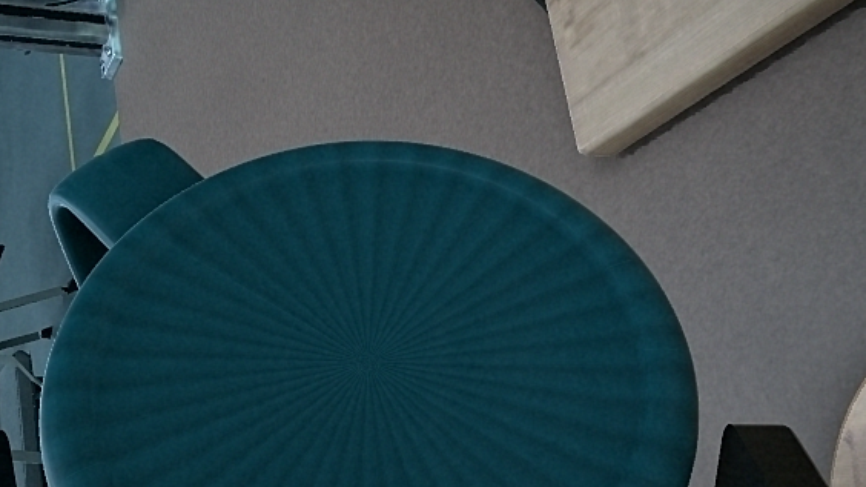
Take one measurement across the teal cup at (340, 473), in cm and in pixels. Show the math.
True span ≈ 7.0 cm
Edges: (44, 473), (690, 473)
Span in pixels = 690 - 44 = 646 px
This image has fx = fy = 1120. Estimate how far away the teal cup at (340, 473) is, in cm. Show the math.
Depth = focal length · true span / span in pixels = 1120 · 7.0 / 646 = 12.1 cm
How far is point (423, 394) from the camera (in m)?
0.128
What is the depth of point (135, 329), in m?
0.134
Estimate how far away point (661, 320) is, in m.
0.133
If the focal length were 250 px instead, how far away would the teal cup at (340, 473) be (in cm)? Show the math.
Depth = focal length · true span / span in pixels = 250 · 7.0 / 646 = 2.7 cm
